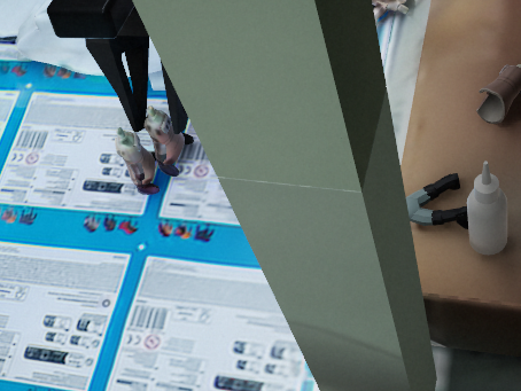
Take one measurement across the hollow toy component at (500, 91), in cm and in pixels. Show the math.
Real size ≈ 4.3 cm
Opposite edges: (482, 119), (518, 64)
Size in pixels = √((518 - 482)² + (119 - 64)²) = 66 px
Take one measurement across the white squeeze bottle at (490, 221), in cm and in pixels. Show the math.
Real size ≈ 2.1 cm
Opposite edges: (468, 221), (506, 221)
Size in pixels = 506 - 468 = 38 px
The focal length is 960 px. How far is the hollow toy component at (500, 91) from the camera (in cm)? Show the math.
Depth = focal length × real size / size in pixels = 960 × 4.3 / 66 = 62.5 cm
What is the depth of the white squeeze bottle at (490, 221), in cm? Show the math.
Depth = focal length × real size / size in pixels = 960 × 2.1 / 38 = 53.1 cm
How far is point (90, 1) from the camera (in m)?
0.56
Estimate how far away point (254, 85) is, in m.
0.28
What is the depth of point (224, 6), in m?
0.26
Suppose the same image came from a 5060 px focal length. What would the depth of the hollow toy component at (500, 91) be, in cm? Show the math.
Depth = focal length × real size / size in pixels = 5060 × 4.3 / 66 = 329.7 cm
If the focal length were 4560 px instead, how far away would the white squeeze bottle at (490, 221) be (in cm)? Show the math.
Depth = focal length × real size / size in pixels = 4560 × 2.1 / 38 = 252.0 cm
